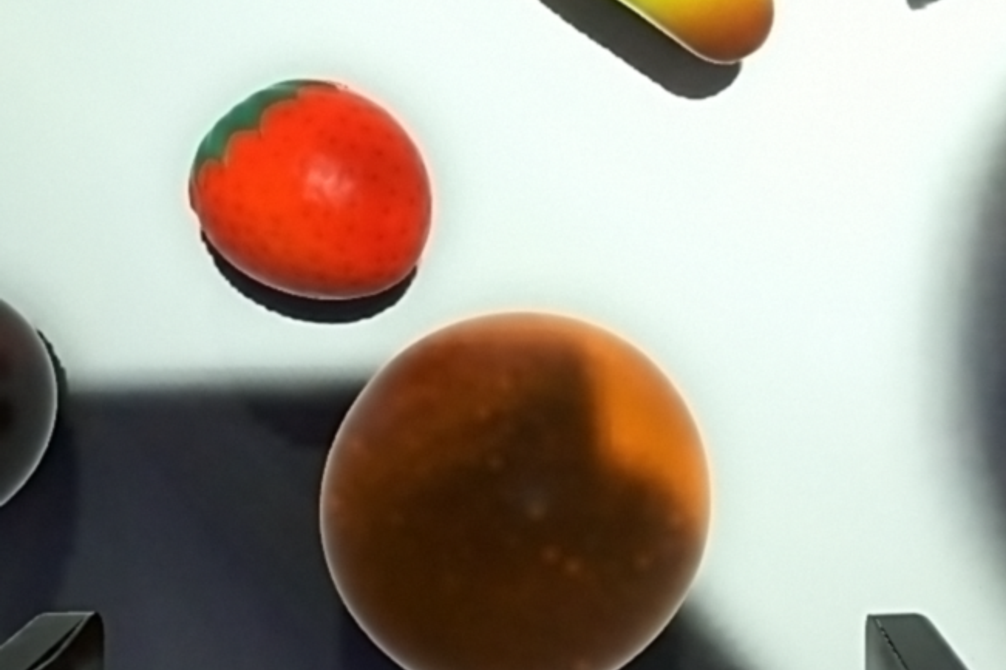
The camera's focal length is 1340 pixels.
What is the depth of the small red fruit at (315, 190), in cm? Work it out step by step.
True size ≈ 4.5 cm
Endpoints: (205, 135), (424, 244)
Size in pixels = √((424 − 205)² + (244 − 135)²) = 245 px
Depth = focal length × true size ÷ size in pixels = 1340 × 4.5 ÷ 245 = 24.6 cm
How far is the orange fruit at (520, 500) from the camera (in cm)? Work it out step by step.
True size ≈ 6.8 cm
Endpoints: (376, 645), (657, 364)
Size in pixels = √((657 − 376)² + (645 − 364)²) = 397 px
Depth = focal length × true size ÷ size in pixels = 1340 × 6.8 ÷ 397 = 23.0 cm
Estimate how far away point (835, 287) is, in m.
0.28
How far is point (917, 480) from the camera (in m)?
0.28
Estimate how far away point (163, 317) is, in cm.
28.6
